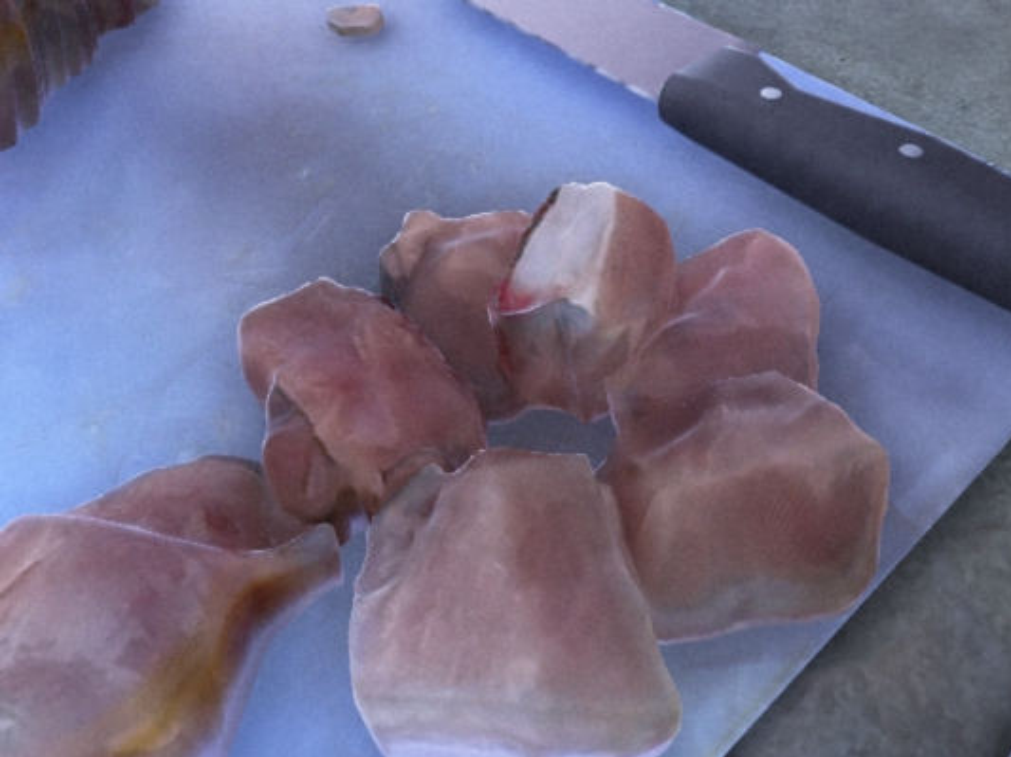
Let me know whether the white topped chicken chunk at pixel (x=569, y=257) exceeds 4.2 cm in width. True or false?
False.
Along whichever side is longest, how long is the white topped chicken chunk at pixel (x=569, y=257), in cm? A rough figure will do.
Approx. 4 cm.
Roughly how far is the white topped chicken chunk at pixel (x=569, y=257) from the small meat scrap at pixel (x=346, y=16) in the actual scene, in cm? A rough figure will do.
Approx. 12 cm.
